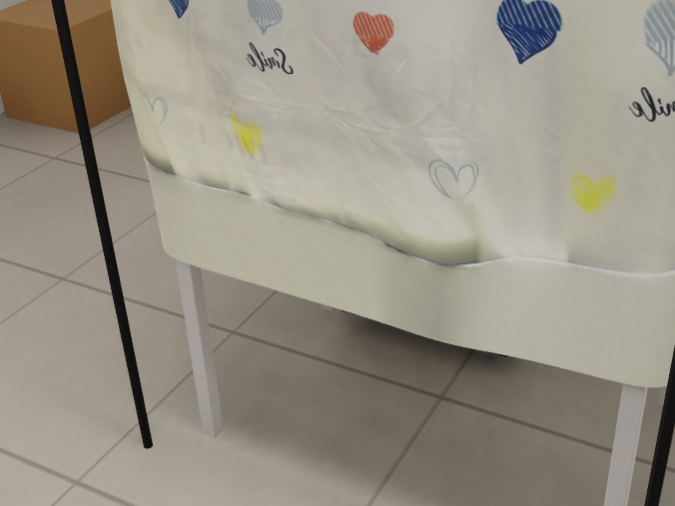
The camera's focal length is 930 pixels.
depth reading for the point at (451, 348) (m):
2.4
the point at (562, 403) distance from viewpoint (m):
2.2
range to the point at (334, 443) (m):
2.1
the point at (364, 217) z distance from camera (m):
1.5
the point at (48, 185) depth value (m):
3.2
